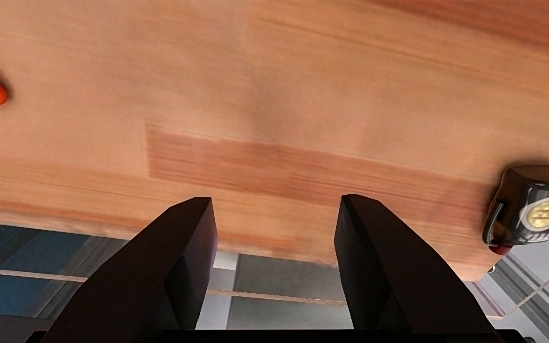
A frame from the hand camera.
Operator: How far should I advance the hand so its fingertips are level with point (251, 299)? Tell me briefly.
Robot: 7.6 inches or so.
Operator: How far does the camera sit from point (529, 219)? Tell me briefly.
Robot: Looks like 4.4 inches.
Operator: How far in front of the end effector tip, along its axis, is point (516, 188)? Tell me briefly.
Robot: That'd be 1.1 inches.
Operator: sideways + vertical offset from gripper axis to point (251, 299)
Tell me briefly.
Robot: Move 1.7 inches to the left and 14.3 inches down.
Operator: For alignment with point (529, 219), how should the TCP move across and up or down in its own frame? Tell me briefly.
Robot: You'd move 4.8 inches to the right and 0.7 inches down.
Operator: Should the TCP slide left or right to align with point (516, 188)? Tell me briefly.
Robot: For point (516, 188), it's right.
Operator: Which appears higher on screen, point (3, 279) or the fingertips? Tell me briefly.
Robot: The fingertips are higher in the picture.
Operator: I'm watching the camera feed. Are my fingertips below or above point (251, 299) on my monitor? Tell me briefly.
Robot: In the shot, the fingertips are above point (251, 299).
